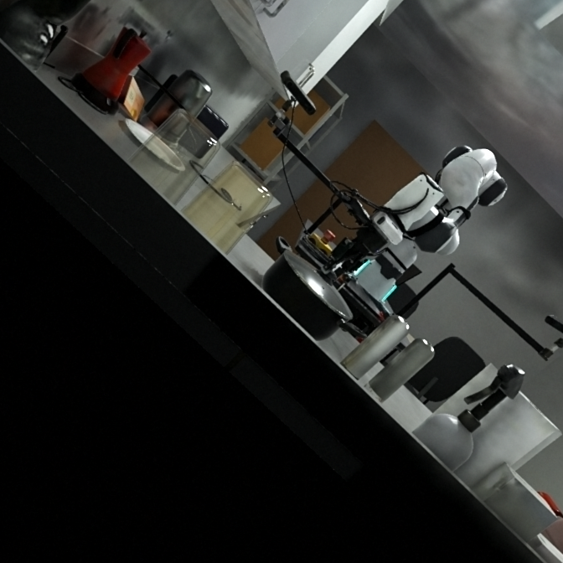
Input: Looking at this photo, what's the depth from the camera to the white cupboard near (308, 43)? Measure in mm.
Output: 1891
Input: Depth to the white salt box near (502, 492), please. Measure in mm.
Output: 856
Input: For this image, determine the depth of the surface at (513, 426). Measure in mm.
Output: 885
